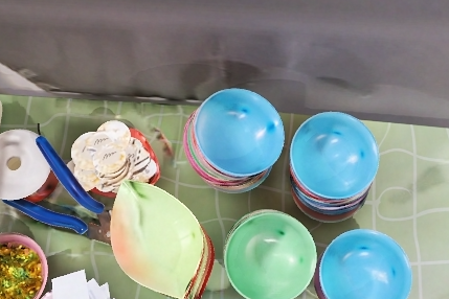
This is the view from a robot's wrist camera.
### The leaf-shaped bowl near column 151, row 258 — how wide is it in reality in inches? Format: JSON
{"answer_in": 3.2}

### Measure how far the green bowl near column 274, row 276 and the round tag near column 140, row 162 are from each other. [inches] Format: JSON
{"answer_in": 7.1}

